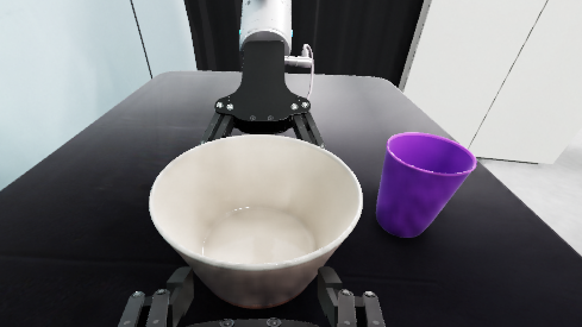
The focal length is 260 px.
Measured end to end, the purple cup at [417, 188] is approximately 94 millimeters.
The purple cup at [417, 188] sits 195 millimeters from the camera.
